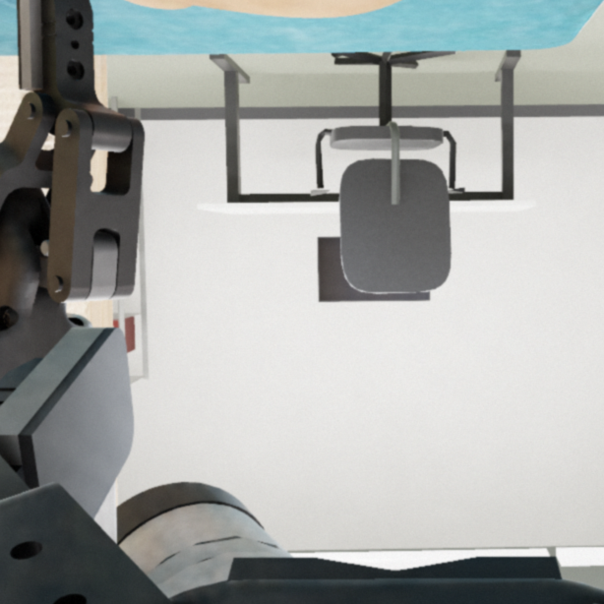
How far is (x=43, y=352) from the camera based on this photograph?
0.316m

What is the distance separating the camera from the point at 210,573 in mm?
356

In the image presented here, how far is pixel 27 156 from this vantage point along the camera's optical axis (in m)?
0.299

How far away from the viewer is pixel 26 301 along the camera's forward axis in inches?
12.22

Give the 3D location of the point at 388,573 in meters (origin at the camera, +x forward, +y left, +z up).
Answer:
(0.083, -0.008, -0.025)

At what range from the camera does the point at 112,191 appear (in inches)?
11.83

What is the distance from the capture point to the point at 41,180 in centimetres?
31.0

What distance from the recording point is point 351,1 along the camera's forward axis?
0.380m

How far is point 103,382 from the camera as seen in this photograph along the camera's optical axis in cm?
13.6

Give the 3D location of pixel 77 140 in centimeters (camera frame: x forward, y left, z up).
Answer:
(28.1, 6.6, 4.9)

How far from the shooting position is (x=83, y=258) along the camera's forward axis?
0.945 ft

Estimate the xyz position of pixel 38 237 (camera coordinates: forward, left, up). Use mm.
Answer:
(322, 88, 22)
